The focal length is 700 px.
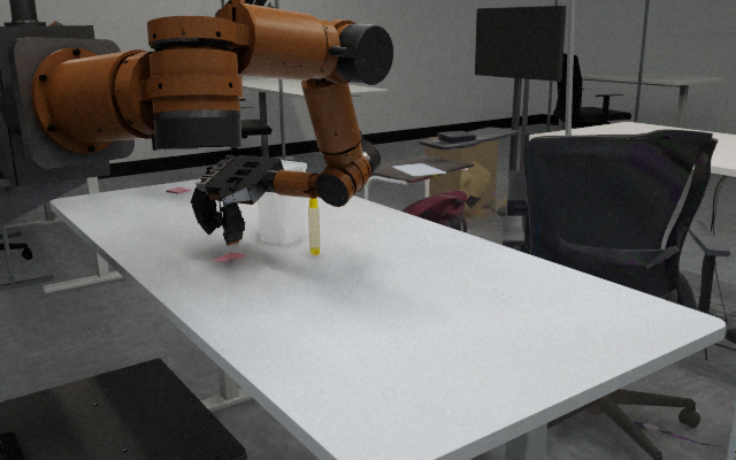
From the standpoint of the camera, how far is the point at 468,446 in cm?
86.6

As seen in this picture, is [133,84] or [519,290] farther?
[519,290]

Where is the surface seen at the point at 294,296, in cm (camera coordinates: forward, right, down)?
(133.8, -13.9, 12.6)

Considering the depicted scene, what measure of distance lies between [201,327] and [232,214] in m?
0.278

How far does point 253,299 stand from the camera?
1323 millimetres

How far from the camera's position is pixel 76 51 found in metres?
1.117

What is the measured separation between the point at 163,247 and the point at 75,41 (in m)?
0.611

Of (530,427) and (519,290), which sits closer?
(530,427)

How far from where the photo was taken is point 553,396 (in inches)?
38.23

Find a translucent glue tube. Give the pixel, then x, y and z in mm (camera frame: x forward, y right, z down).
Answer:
(315, 228), at (1546, -115, -4)

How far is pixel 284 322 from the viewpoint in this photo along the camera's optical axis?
1.220 m

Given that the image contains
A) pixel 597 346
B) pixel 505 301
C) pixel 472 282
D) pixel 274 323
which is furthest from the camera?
pixel 472 282

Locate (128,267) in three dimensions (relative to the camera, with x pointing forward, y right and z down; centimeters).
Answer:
(150.7, -51.5, 8.0)

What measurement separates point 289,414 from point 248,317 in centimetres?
33.8

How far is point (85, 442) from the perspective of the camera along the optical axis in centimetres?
152.4

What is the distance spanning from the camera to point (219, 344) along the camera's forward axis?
1139 mm

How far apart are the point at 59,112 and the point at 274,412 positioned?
56.1 centimetres

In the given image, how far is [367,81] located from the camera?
1.171 meters
